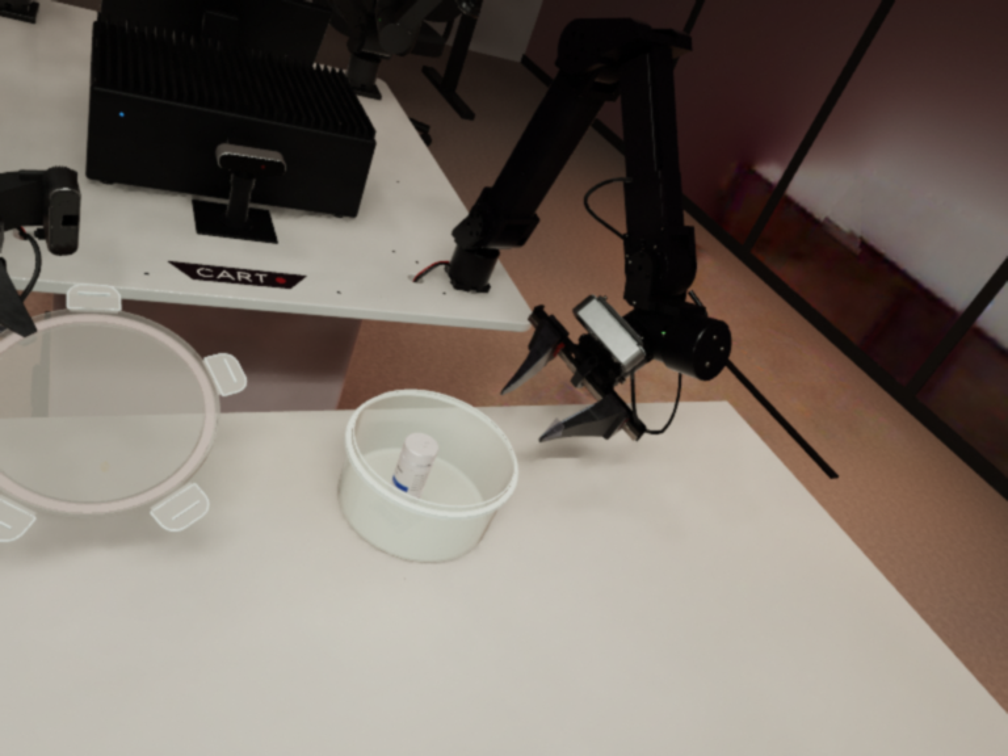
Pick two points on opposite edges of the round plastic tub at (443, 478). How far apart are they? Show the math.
Physical size ≈ 15.0 cm
Edge pixels: (342, 464), (514, 489)
Size in the image = √((514 − 342)² + (489 − 464)²) = 174 px
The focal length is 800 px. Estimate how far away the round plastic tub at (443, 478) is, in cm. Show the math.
Distance = focal length × physical size / size in the image = 800 × 15.0 / 174 = 69.0 cm
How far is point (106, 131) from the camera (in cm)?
96.0
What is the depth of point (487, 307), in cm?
109.4
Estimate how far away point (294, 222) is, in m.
1.098
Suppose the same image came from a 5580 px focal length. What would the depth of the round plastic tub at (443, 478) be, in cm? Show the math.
Distance = focal length × physical size / size in the image = 5580 × 15.0 / 174 = 481.0 cm
